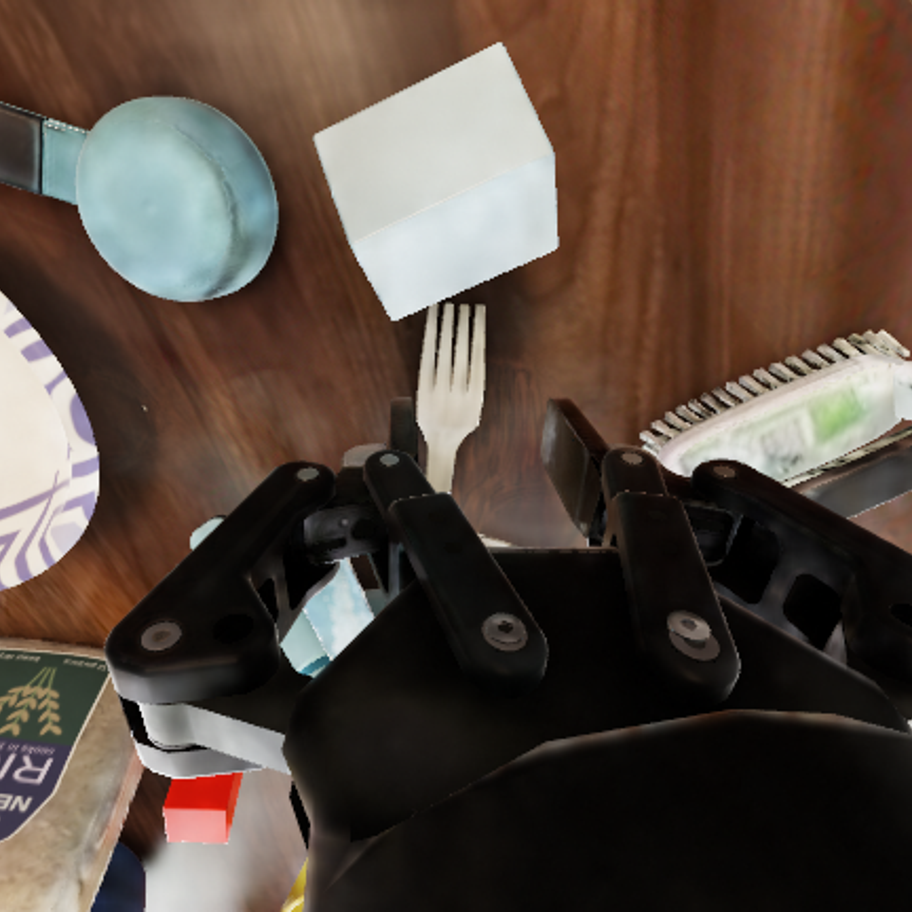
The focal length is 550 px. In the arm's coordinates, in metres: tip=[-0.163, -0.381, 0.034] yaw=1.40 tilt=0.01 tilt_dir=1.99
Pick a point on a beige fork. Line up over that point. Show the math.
Beige fork: pixel (440, 423)
Where the gripper would land: (459, 373)
Offset right in the image ~ -0.007 m
Offset up in the image ~ -0.020 m
Image right, in the arm's axes = (cos(yaw), sin(yaw)) = (cos(1.40), sin(1.40)) = (0.170, 0.985)
Image up, in the arm's axes = (-sin(yaw), cos(yaw)) = (-0.985, 0.170)
Move = offset right * image right + offset up * image up = -0.007 * (0.170, 0.985) + (-0.020) * (-0.985, 0.170) = (0.019, -0.010) m
Goal = tip + move = (-0.163, -0.381) + (0.019, -0.010) = (-0.144, -0.391) m
Distance to move = sqrt(0.019**2 + (-0.010)**2) = 0.021 m
Lined up before the move (within 0.02 m)? 0.021 >= 0.02, so no
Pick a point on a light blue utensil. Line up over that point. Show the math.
Light blue utensil: pixel (214, 197)
Where the gripper would land: (459, 373)
Offset right in the image ~ -0.079 m
Offset up in the image ~ 0.062 m
Image right, in the arm's axes = (cos(yaw), sin(yaw)) = (cos(1.40), sin(1.40)) = (0.170, 0.985)
Image up, in the arm's axes = (-sin(yaw), cos(yaw)) = (-0.985, 0.170)
Move = offset right * image right + offset up * image up = -0.079 * (0.170, 0.985) + 0.062 * (-0.985, 0.170) = (-0.074, -0.067) m
Goal = tip + move = (-0.163, -0.381) + (-0.074, -0.067) = (-0.237, -0.448) m
Distance to move = sqrt((-0.074)**2 + (-0.067)**2) = 0.100 m
Lined up before the move (within 0.02 m)? 0.100 >= 0.02, so no
